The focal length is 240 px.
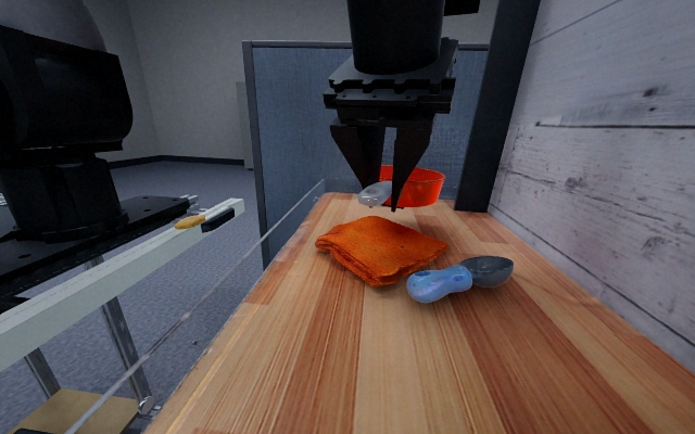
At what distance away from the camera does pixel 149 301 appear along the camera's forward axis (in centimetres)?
100.8

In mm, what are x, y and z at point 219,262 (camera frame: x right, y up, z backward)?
(-683, -241, -1306)

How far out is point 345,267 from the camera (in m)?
0.20

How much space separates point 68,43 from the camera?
0.17 metres

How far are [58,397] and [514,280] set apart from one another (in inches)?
38.16

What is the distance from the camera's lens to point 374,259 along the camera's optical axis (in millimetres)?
197

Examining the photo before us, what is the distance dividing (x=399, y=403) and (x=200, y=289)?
4.007 ft

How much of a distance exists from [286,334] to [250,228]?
1.72 metres

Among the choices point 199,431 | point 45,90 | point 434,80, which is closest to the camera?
point 199,431

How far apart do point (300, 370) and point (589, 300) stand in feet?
0.68

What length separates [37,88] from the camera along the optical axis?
5.97 inches

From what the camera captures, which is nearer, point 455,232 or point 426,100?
point 426,100

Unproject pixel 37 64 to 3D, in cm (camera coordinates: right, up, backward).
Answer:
(-19.8, 9.7, -15.6)

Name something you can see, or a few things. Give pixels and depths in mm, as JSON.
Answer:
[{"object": "orange cloth", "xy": [354, 247], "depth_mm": 218}, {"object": "scoop", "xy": [425, 283], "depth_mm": 157}]

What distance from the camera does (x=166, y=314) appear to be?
0.94 m

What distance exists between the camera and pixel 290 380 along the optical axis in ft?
0.37

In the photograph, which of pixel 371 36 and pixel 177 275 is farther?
pixel 177 275

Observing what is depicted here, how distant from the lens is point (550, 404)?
10.8 centimetres
